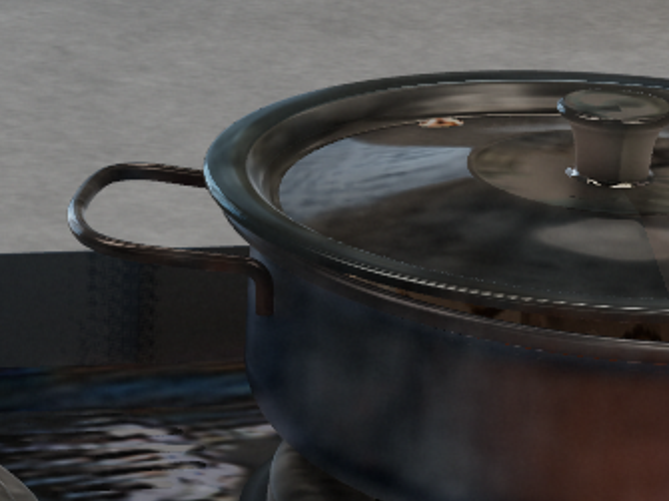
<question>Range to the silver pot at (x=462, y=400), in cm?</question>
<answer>49.7cm</answer>
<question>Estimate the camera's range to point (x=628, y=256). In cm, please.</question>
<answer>50.5cm</answer>
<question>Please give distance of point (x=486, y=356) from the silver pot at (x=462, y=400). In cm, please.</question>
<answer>0.6cm</answer>
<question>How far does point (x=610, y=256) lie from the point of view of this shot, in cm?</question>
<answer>50.5cm</answer>
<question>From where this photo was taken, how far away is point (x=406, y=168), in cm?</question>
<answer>53.3cm</answer>
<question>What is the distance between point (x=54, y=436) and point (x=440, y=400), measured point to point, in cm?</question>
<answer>8.0cm</answer>
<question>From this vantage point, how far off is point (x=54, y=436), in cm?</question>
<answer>56.2cm</answer>
